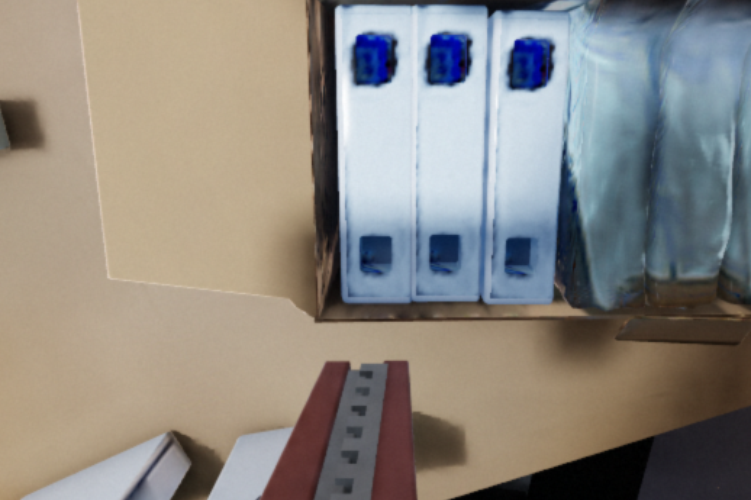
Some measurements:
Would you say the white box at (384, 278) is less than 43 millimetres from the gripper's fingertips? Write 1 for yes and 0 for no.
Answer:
0
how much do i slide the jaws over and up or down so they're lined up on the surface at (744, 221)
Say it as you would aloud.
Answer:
Right: one hundred three millimetres, then up: twelve millimetres.
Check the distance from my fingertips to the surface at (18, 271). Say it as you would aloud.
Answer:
Two hundred thirty-eight millimetres.
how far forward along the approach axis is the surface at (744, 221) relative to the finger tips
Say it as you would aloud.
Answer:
Seventy-three millimetres.
